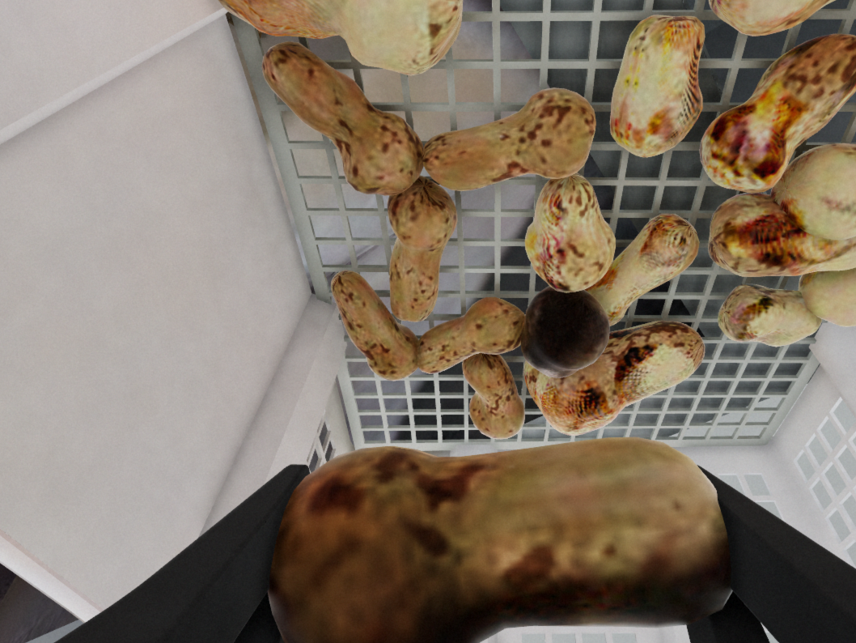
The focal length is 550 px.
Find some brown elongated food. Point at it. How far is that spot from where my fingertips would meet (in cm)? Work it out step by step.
Where the fingertips would meet: at (491, 495), depth ≈ 8.8 cm
Brown elongated food: at (588, 539), depth ≈ 6.6 cm
Forward = object depth - fingertip depth = 6.6 - 8.8 = -2.2 cm
Right of the fingertips ≈ 1.1 cm
Down from the fingertips ≈ -0.2 cm
Straight-line distance = √(forward² + right² + down²) = √((-2.2)² + 1.1² + (-0.2)²) = 2.5 cm
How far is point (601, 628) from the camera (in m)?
0.30
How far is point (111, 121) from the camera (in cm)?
14.5
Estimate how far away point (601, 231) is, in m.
0.22
